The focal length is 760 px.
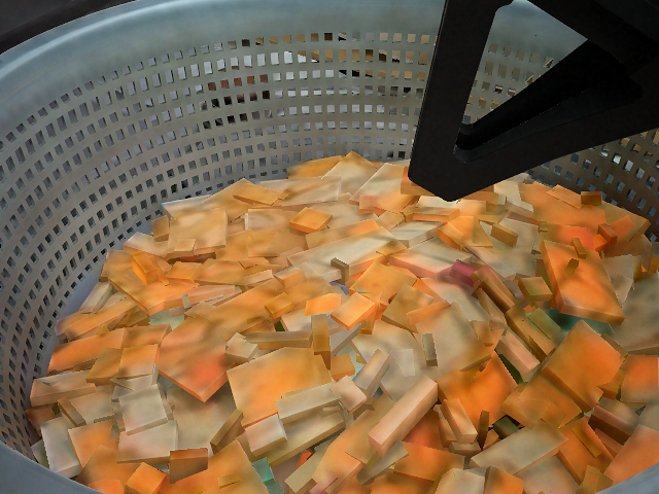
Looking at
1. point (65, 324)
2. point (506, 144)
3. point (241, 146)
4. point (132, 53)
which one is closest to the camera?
point (506, 144)

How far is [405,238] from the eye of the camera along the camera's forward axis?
0.27m

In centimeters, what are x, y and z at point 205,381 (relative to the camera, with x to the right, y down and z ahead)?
(-3.7, 4.0, 22.7)

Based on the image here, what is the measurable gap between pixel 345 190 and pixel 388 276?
86 millimetres

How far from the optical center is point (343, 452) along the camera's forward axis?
8.04 inches

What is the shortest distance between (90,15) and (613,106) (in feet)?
0.67

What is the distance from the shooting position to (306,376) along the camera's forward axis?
0.22 m

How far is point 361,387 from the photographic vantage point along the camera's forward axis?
0.21 metres

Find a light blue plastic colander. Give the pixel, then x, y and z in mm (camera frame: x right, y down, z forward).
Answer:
(30, 63), at (-104, -64, 263)

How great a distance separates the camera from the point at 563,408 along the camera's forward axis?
0.22 meters

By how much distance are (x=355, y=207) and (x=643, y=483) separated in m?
0.19

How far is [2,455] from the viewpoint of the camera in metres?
0.13

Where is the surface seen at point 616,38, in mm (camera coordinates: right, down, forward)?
(60, -43, 158)

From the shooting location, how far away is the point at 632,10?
0.14 m

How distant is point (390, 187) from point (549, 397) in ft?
0.40

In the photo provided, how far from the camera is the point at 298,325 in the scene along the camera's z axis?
235mm

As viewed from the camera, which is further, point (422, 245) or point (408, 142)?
point (408, 142)

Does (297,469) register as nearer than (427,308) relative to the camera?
Yes
